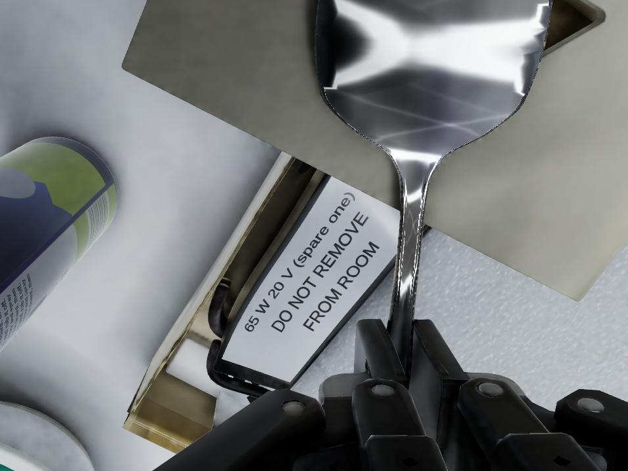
depth to the spot at column 379, row 89 (metres): 0.138
the spot at column 543, row 26 to the spot at column 147, row 94 straight line (metres): 0.186
the spot at column 147, row 94 depth from viewpoint (metres): 0.271
viewer distance to the spot at column 500, row 93 (metres): 0.138
which nearer the spot at column 569, row 246 or the spot at column 543, row 26: spot at column 543, row 26
the spot at column 491, row 133 depth (from camera) (metres): 0.143
the spot at column 152, row 29 z distance from camera (metres): 0.135
est. distance the spot at column 152, row 29 to the spot at column 491, row 133 (metres): 0.079
